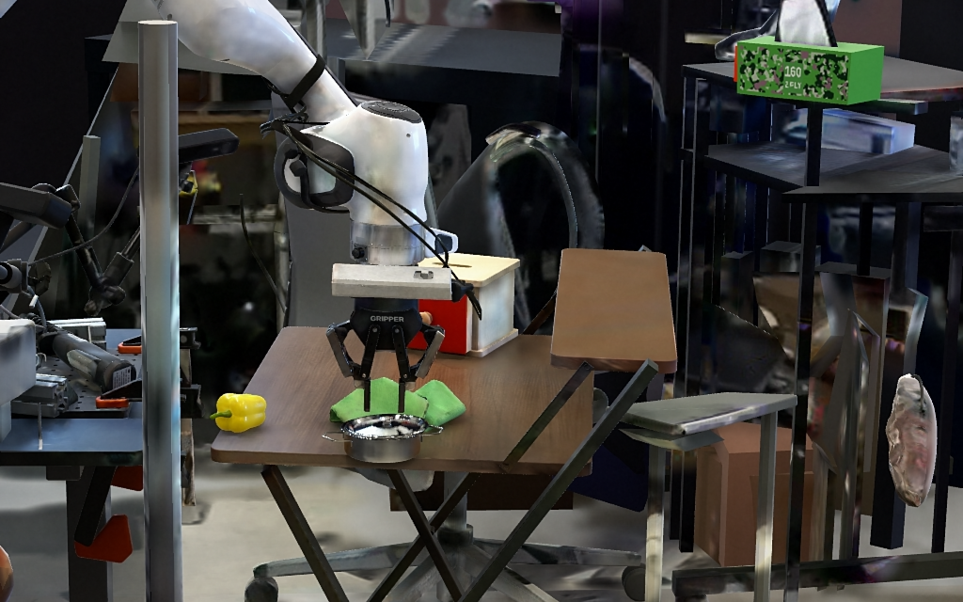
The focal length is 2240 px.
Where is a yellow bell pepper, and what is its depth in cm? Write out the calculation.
Pixel: (249, 408)
Edge pixels: (236, 432), (238, 394)
Span in pixels = √((238 − 236)² + (432 − 394)²) = 38 px
Real span ≈ 4.6 cm
Depth = focal length × real span ÷ span in pixels = 2240 × 4.6 ÷ 38 = 271.2 cm
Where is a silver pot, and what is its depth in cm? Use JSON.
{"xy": [376, 448], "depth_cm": 259.6}
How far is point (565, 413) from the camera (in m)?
2.833
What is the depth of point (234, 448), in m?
2.652
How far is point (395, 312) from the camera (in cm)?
259.5
